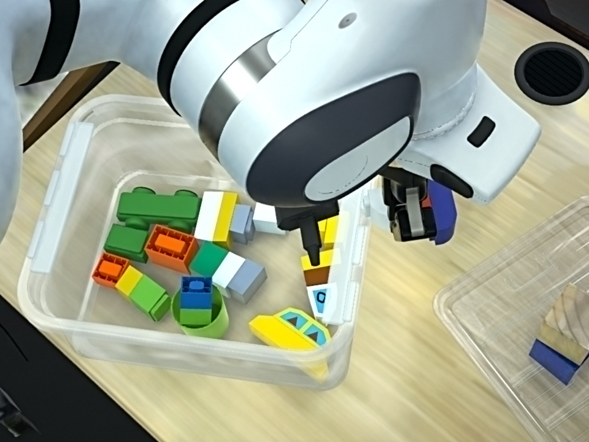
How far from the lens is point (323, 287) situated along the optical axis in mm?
976

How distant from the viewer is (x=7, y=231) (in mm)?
1078

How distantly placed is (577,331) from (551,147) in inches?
11.04

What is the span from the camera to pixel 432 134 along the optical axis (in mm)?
567

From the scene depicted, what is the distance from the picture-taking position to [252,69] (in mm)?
475

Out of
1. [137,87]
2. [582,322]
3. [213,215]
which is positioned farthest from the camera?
[137,87]

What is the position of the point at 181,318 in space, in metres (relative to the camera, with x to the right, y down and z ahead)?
(-0.115, 0.100, 0.939)

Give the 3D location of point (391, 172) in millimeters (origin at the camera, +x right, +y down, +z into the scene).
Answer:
(68, -35, 650)

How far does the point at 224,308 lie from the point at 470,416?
27.5 centimetres

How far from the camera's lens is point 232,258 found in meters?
1.000

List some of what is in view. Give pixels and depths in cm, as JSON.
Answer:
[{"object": "green toy", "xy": [185, 210], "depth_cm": 102.8}, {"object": "blue block", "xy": [558, 364], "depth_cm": 91.3}, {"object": "orange block", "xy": [185, 248], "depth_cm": 101.1}, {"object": "natural wood block", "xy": [584, 312], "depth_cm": 86.5}]

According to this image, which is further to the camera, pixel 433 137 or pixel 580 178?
pixel 580 178

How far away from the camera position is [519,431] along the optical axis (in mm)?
926

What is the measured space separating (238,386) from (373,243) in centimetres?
21.9

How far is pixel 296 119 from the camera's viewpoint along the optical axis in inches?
18.29

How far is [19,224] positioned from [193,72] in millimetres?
651

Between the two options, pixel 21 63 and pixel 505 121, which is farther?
pixel 505 121

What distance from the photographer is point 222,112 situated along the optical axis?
483 mm
